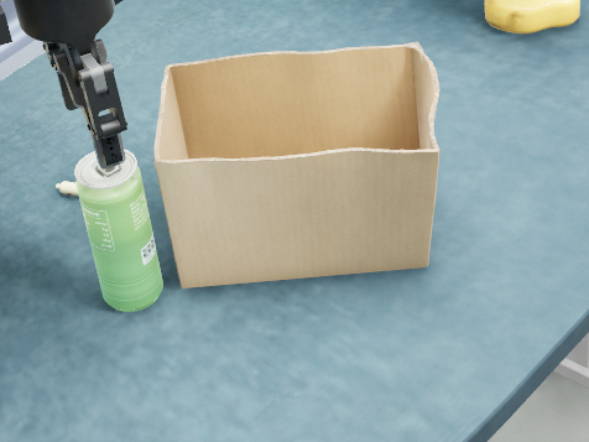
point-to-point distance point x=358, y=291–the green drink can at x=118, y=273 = 0.7 feet
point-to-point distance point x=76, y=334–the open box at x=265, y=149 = 0.8 feet
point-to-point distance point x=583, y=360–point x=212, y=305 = 3.3 feet
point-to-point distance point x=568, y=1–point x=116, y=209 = 1.9 feet
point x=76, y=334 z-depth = 4.4 feet
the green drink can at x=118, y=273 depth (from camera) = 4.3 feet
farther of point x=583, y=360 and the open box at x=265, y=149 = Point x=583, y=360
